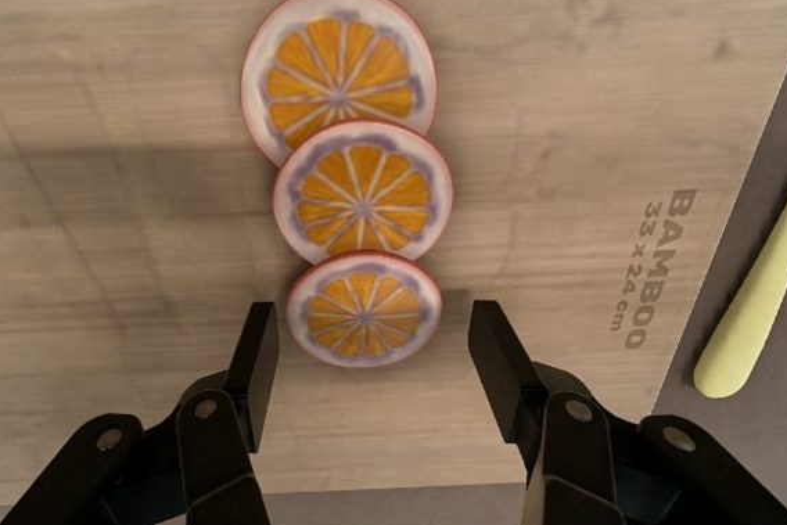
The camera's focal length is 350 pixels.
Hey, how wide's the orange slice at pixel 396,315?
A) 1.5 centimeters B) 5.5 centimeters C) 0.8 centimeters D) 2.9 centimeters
B)

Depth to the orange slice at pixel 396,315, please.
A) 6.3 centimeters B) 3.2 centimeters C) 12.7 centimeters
C)

